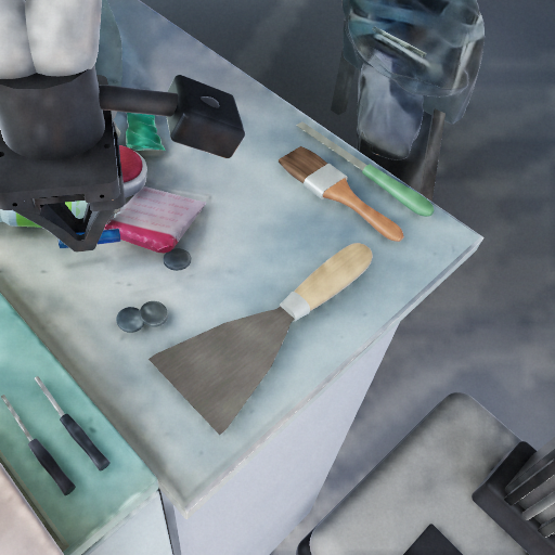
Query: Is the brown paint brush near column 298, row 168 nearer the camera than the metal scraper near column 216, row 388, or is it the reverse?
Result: the metal scraper
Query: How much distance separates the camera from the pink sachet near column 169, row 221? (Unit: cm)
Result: 49.0 centimeters
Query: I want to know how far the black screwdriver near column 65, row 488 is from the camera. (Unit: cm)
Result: 33.6 centimeters
